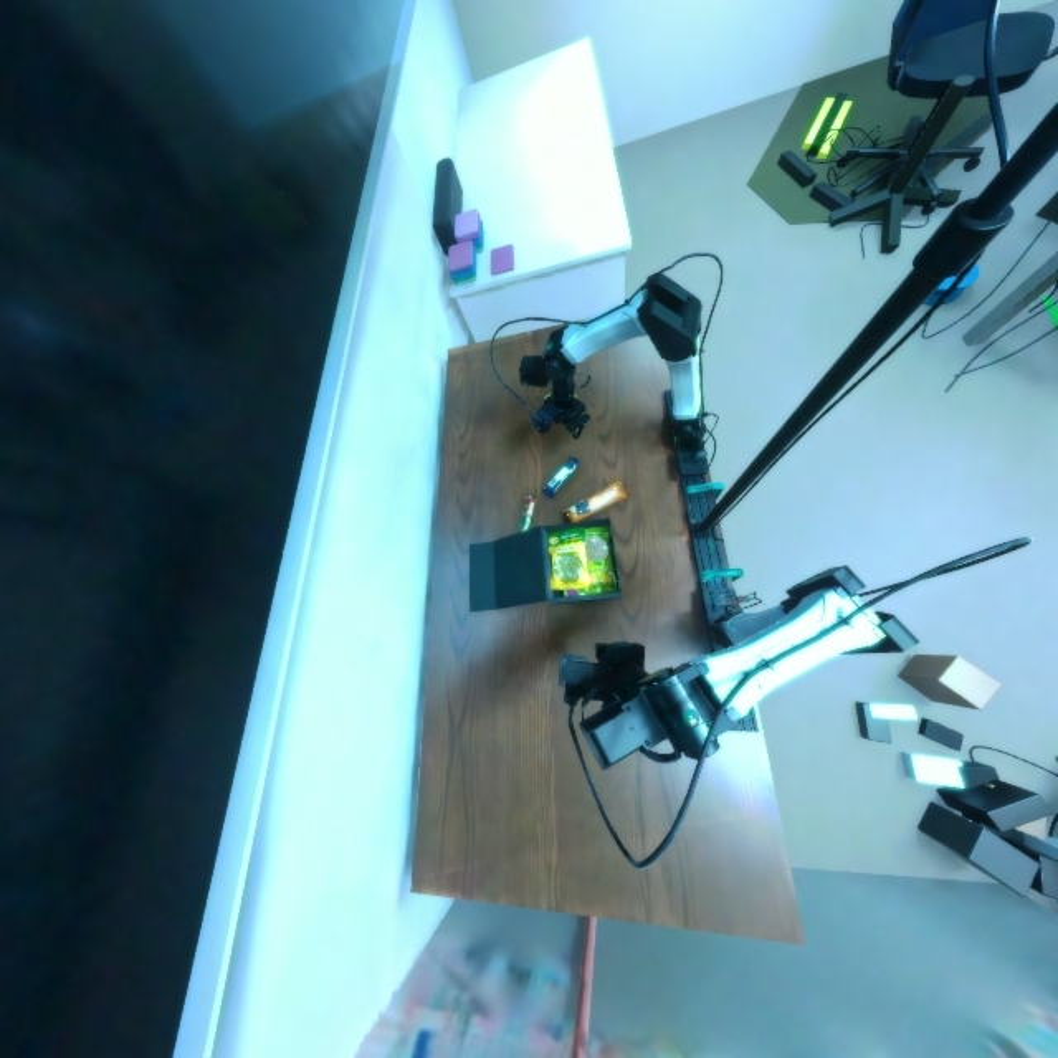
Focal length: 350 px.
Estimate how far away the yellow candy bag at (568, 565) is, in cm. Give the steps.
Physical size ≈ 15.6 cm
Endpoints: (566, 531), (570, 588)
Size in the image = √((570 − 566)² + (588 − 531)²) = 57 px
Distance = focal length × physical size / size in the image = 350 × 15.6 / 57 = 95.8 cm
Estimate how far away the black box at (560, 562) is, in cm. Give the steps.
Physical size ≈ 42.3 cm
Endpoints: (469, 571), (616, 558)
Size in the image = √((616 − 469)² + (571 − 558)²) = 148 px
Distance = focal length × physical size / size in the image = 350 × 42.3 / 148 = 100.0 cm
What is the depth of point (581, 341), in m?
0.689
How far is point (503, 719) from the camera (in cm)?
87.6
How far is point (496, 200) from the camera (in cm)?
155.5
